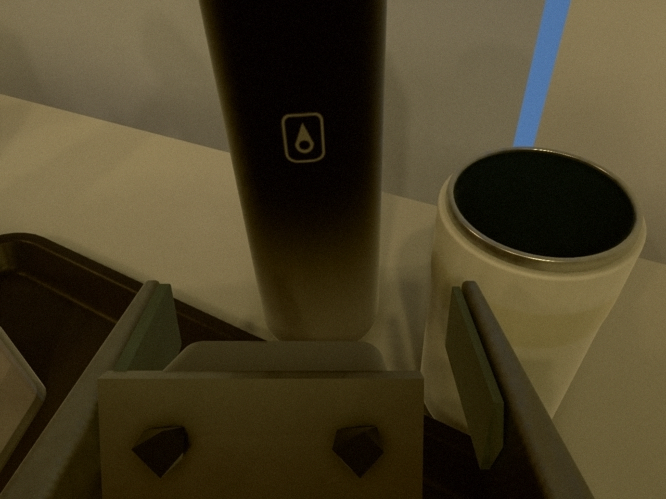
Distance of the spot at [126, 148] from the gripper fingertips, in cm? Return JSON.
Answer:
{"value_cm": 40.6}
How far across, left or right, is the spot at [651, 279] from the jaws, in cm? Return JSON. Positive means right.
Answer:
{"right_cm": 21.6}
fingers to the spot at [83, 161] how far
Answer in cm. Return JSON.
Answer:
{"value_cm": 40.9}
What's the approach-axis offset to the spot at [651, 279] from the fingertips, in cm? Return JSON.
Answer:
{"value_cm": 17.3}
